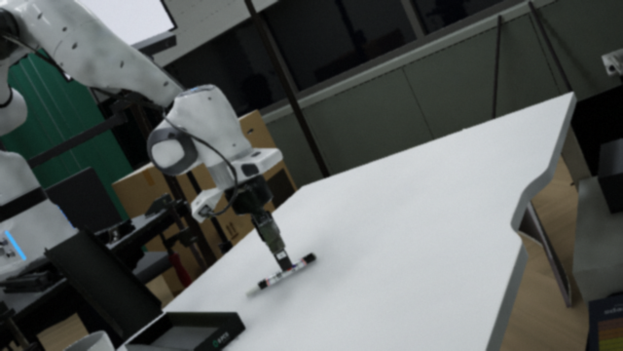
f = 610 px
how about the point at [164, 145], is it farther than 2 m from the camera
Answer: Nope.
How far is it from the point at [13, 329] over to the point at [306, 287]?
Answer: About 0.551 m.
Need the closer of the point at [593, 196] and the point at [13, 329] to the camera.
Answer: The point at [13, 329].
Verify: the point at [306, 287] has smaller depth from the camera than the point at [372, 344].
Answer: Nope.
Is the point at [432, 224] nearer the camera than the point at [591, 200], or is it the reverse?
Answer: The point at [432, 224].
